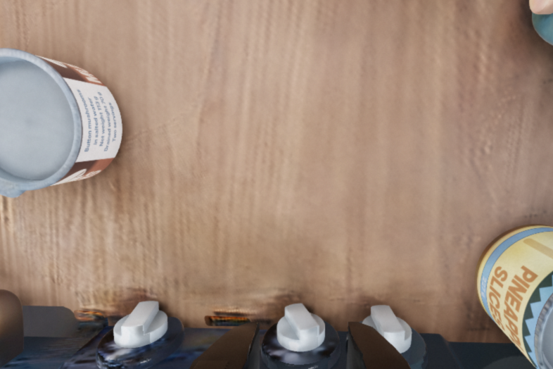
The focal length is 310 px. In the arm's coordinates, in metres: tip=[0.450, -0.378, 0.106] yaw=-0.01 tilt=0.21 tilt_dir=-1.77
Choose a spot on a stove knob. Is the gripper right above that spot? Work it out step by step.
Stove knob: at (308, 325)
Going straight down, the gripper lands at: (308, 296)
Gap right in the image ≈ 0.001 m
Gap up in the image ≈ -0.002 m
Image right, in the arm's axes = (cos(yaw), sin(yaw)) = (cos(-0.01), sin(-0.01)) = (1.000, -0.010)
Image up, in the arm's axes = (-sin(yaw), cos(yaw)) = (0.010, 1.000)
Move = gap right × image right + gap up × image up = 0.001 × (1.000, -0.010) + (-0.002) × (0.010, 1.000) = (0.001, -0.002) m
New position = tip + move = (0.450, -0.378) + (0.001, -0.002) = (0.451, -0.380) m
Distance to move = √(0.001² + (-0.002)²) = 0.002 m
Lined up (within 0.02 m)? 0.002 < 0.02, so yes
